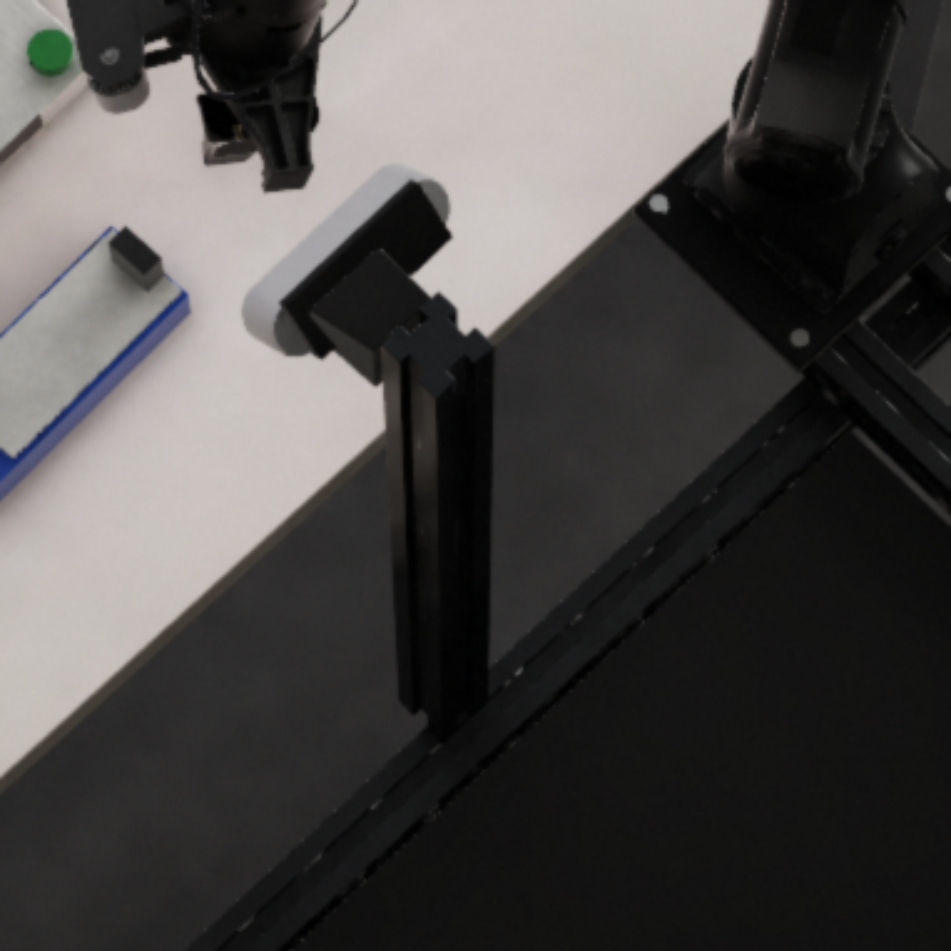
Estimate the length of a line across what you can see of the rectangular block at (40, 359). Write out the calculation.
Real size ≈ 5.7 cm
Endpoints: (8, 326), (91, 411)
Size in the image = √((91 − 8)² + (411 − 326)²) = 119 px
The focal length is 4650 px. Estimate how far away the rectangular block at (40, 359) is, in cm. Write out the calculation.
Depth = focal length × real size / size in the image = 4650 × 5.7 / 119 = 222.7 cm
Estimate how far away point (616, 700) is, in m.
2.163
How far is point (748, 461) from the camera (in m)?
2.209
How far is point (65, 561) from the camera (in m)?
2.189
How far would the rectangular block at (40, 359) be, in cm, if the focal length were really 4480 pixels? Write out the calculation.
Depth = focal length × real size / size in the image = 4480 × 5.7 / 119 = 214.6 cm
